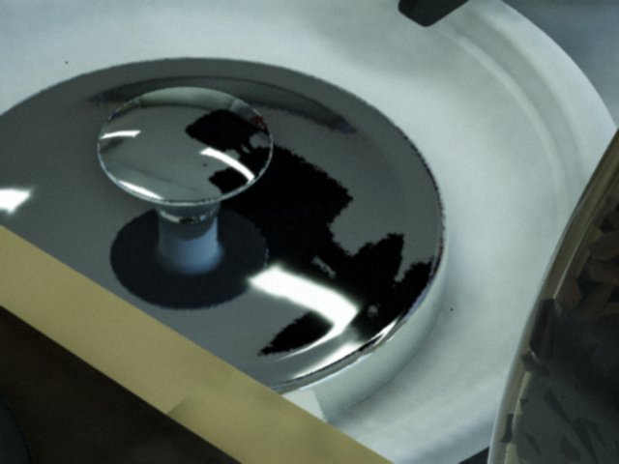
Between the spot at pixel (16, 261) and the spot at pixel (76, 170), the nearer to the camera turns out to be the spot at pixel (16, 261).
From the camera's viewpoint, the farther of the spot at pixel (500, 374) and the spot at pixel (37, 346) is the spot at pixel (500, 374).
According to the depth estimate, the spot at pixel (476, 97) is 625 mm from the camera.
